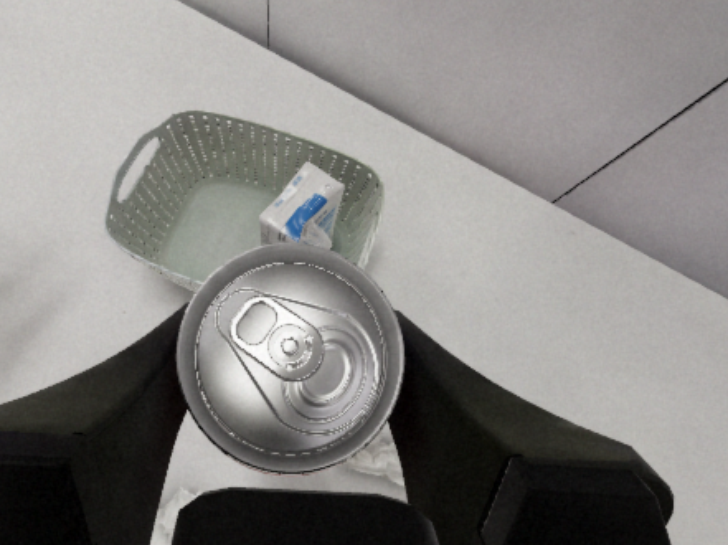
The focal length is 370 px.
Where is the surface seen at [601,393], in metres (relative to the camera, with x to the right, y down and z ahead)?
(0.196, 0.107, 0.397)

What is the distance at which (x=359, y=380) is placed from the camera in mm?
90

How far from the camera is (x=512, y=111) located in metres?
0.391

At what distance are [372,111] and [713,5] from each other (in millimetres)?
272

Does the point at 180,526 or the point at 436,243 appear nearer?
the point at 180,526

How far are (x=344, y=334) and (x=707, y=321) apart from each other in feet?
1.566

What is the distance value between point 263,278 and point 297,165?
272mm

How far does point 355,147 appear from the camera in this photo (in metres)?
0.430

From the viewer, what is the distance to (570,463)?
2.30 inches

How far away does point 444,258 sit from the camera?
0.408 meters

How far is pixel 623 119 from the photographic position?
1.172 ft

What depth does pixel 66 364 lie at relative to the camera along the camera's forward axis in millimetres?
283

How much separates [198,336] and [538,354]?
0.369 m

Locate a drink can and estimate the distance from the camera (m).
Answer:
(296, 372), 0.085 m

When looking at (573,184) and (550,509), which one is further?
(573,184)

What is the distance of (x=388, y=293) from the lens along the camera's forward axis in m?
0.381

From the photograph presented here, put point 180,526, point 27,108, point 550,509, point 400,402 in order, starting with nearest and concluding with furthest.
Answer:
point 180,526, point 550,509, point 400,402, point 27,108

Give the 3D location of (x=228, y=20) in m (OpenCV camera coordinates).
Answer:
(-0.198, -0.349, 0.459)
